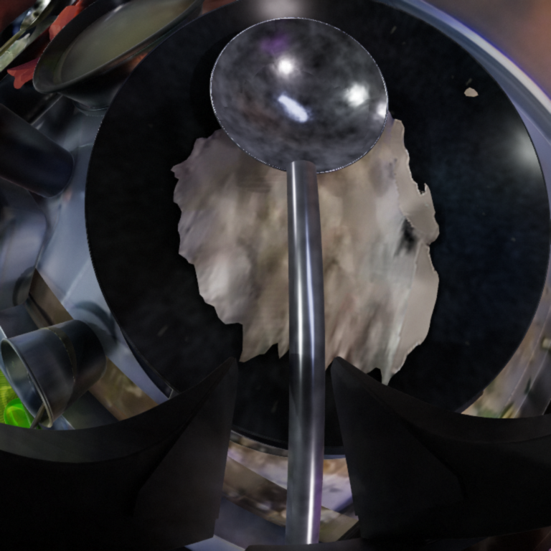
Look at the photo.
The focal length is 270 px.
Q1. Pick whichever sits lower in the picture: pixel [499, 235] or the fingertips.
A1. The fingertips are lower in the picture.

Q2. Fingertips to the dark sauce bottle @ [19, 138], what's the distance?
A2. The gap is 337 mm.

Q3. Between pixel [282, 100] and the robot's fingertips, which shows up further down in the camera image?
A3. In the camera image, the robot's fingertips appear further down.

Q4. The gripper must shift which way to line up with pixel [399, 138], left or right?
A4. Right!

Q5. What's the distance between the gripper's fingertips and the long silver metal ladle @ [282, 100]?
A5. Estimated at 189 mm.

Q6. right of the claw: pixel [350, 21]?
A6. yes

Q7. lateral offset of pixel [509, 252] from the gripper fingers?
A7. Approximately 201 mm right.

